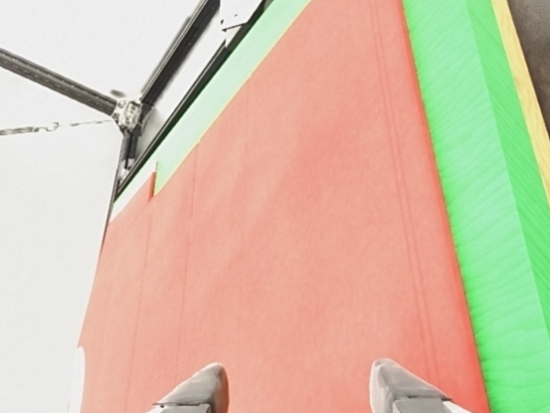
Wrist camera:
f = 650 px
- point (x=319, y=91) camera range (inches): 14
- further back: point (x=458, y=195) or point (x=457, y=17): point (x=457, y=17)
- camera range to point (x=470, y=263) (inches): 8
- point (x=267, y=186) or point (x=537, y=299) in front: point (x=537, y=299)
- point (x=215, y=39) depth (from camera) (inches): 34
